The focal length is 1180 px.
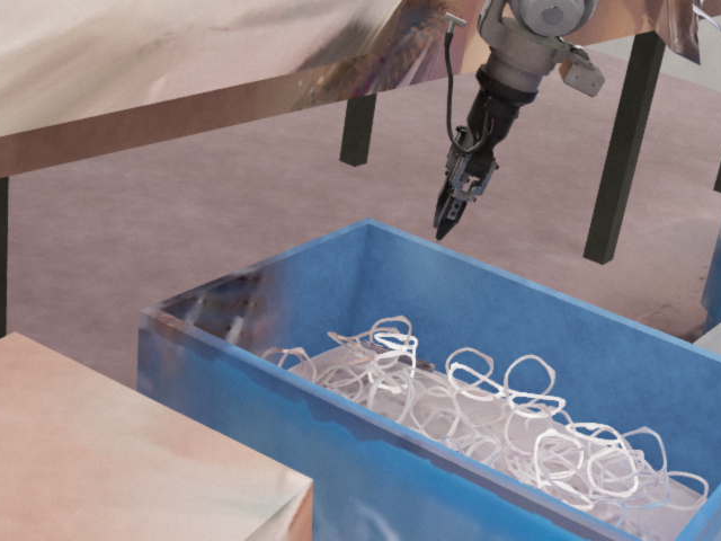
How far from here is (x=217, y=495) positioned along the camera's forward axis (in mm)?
744

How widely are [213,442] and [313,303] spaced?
0.691 metres

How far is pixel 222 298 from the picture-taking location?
1.318 metres

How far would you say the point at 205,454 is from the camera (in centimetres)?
78.2

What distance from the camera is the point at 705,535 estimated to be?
1.031 m

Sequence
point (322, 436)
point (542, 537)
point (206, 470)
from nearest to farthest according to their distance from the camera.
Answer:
point (206, 470)
point (542, 537)
point (322, 436)

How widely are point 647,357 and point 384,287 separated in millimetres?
360

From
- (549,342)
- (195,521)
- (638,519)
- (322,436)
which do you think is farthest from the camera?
(549,342)

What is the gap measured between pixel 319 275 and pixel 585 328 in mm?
333

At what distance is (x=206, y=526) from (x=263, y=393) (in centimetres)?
44.5

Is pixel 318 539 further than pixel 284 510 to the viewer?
Yes

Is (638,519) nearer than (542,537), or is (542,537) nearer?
(542,537)

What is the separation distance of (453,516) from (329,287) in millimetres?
497

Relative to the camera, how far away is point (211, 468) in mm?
769

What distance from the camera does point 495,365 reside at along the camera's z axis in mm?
1472

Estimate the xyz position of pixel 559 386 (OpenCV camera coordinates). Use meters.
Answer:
(0.240, 0.140, 1.426)

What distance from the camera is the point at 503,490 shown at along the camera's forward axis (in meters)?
1.023

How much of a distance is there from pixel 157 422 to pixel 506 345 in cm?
72.0

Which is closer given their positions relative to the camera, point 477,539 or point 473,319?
point 477,539

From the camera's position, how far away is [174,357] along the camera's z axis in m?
1.216

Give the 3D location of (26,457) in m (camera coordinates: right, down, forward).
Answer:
(-0.213, 0.119, 0.753)

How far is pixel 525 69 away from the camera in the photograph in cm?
123.3

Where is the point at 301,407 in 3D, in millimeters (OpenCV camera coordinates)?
(-57, 131, 1133)
